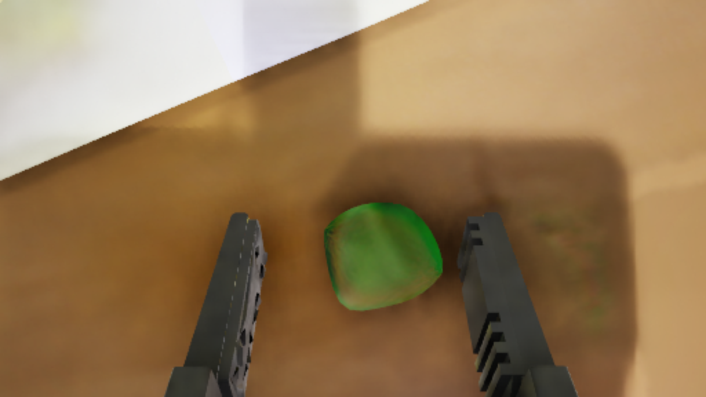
Depth to the loose leaf near [384, 248], please. [cm] No need to be exact.
12
Tell me how far into the scene point [210, 320] sits, measured from the camera. [cm] No need to be exact.
9
Please report the distance between the lens and point [534, 168]. [cm] No need to be exact.
13
depth from camera for point [655, 29]
[cm] No need to be exact.
13
How far does the camera sit from point [670, 353]? [cm] No need to be exact.
13
